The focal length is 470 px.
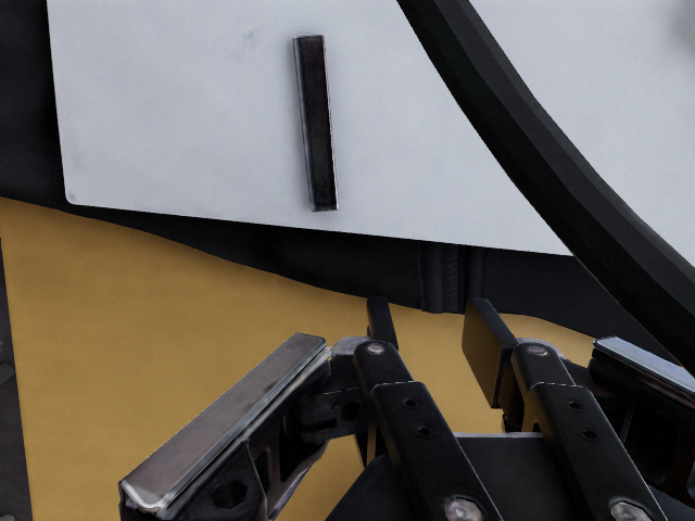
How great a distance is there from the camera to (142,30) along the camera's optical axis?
154 mm

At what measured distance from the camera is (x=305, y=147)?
6.41 inches

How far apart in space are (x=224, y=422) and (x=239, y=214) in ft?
0.328

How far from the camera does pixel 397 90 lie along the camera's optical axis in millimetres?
161

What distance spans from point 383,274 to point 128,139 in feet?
0.351

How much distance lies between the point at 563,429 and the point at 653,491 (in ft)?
0.058

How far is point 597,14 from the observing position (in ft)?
0.507

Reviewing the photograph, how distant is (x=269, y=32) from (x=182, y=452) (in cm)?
13.1

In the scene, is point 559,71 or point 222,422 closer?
point 222,422

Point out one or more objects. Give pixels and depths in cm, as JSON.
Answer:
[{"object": "flat bar", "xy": [306, 80], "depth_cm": 15.6}]

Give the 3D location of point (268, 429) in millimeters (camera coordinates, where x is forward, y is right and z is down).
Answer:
(99, -17, 36)

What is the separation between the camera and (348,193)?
173 mm

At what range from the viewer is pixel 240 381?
3.99 inches

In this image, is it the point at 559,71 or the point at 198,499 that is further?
the point at 559,71

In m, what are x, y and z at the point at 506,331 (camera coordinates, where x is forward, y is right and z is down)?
(0.141, 0.048, 0.022)

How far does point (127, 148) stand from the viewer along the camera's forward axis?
0.545 ft

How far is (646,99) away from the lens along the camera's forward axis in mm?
163

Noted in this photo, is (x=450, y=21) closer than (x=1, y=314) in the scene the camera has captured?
Yes
